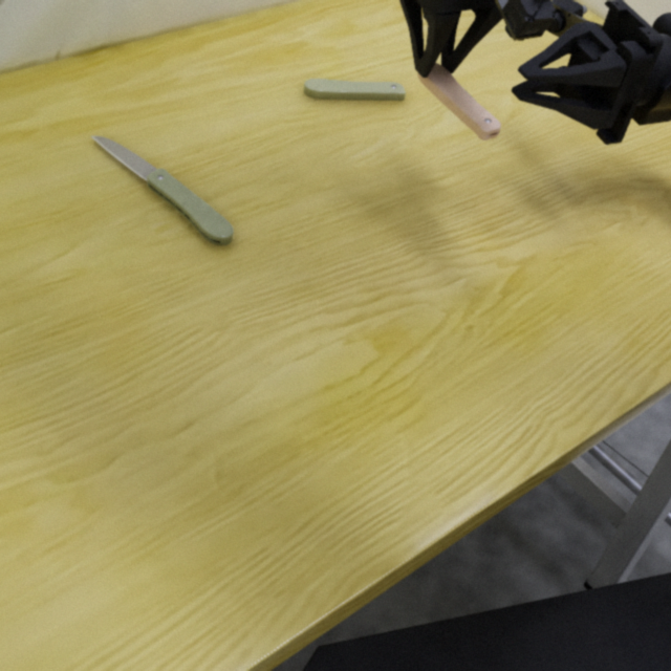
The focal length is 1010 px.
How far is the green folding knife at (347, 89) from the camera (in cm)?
101.0
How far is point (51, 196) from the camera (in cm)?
82.1
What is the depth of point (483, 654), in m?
1.135
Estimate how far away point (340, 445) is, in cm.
69.2
